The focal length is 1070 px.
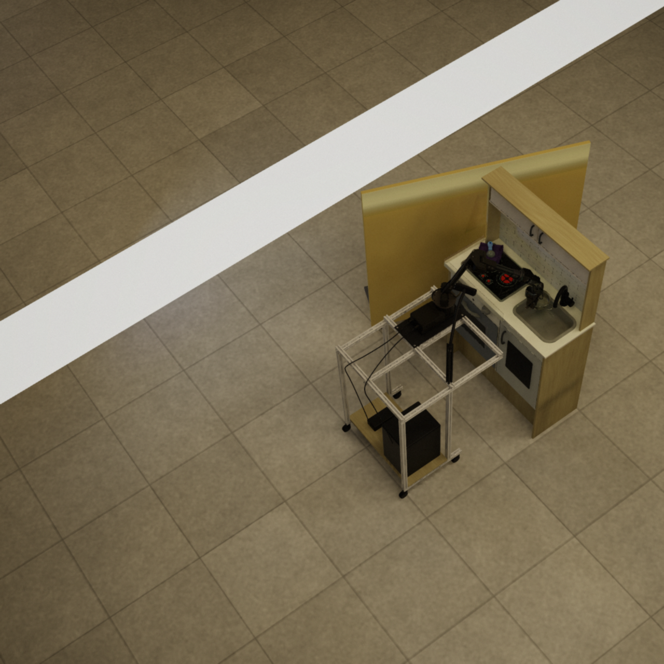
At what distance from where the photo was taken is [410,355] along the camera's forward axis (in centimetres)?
450.8

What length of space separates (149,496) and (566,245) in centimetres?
220.6

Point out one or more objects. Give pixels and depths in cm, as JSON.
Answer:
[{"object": "door", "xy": [524, 372], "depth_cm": 467.0}]

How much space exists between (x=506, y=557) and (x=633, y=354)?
4.120 ft

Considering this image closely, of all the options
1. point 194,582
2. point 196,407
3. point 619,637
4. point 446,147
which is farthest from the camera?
point 446,147

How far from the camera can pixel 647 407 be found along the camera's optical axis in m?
5.020

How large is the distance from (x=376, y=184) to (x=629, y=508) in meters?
2.306

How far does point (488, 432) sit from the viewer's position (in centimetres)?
500.6

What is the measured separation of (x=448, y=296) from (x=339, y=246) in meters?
1.335

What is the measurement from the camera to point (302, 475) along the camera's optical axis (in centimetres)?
494.7

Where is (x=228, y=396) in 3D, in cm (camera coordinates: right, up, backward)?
(-50.6, -31.6, -523.7)

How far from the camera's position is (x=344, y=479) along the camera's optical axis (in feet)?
16.144

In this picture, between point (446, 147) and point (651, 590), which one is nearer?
point (651, 590)

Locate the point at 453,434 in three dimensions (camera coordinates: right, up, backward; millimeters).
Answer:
(569, -482, -5014)

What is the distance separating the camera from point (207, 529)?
482.1 centimetres

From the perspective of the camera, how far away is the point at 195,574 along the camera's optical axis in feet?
15.414

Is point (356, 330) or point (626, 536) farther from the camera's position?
point (356, 330)

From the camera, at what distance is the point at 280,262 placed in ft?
18.755
